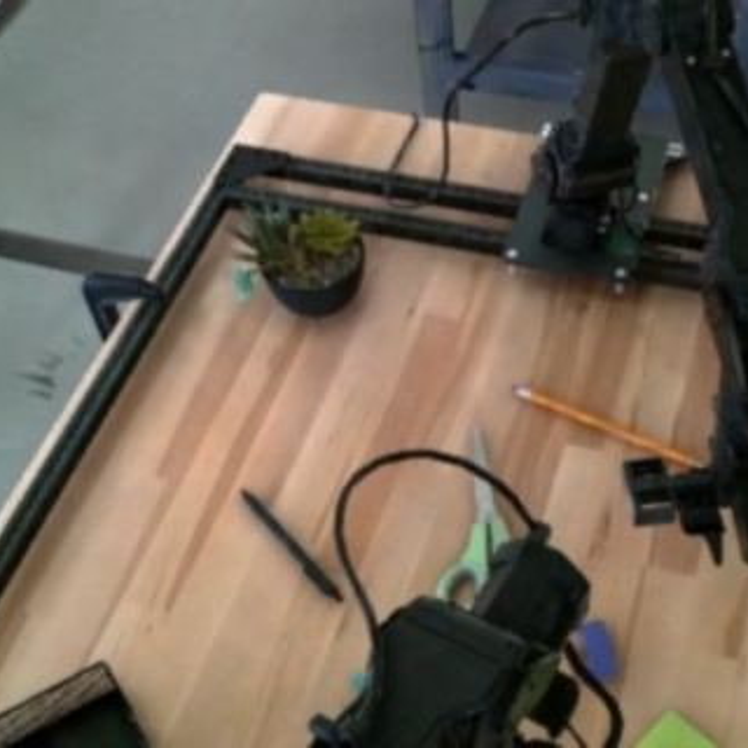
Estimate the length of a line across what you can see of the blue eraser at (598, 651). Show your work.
Physical span ~ 4.6 cm
Opposite edges: (591, 622), (606, 677)
Span in pixels = sqrt((606 - 591)**2 + (677 - 622)**2) = 57 px
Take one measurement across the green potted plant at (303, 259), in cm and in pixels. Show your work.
Physical span ~ 11.4 cm
Opposite edges: (243, 242), (361, 277)
Span in pixels = sqrt((361 - 243)**2 + (277 - 242)**2) = 123 px
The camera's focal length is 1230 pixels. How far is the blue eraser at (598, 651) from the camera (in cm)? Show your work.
Distance = focal length * physical span / span in pixels = 1230 * 4.6 / 57 = 99.3 cm
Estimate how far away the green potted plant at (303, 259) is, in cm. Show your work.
Distance = focal length * physical span / span in pixels = 1230 * 11.4 / 123 = 114.0 cm
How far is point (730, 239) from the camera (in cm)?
74.3
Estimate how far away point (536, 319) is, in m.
1.17
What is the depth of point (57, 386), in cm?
220.2
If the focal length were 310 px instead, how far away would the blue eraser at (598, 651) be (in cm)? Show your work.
Distance = focal length * physical span / span in pixels = 310 * 4.6 / 57 = 25.0 cm
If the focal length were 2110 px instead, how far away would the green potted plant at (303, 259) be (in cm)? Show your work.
Distance = focal length * physical span / span in pixels = 2110 * 11.4 / 123 = 195.6 cm
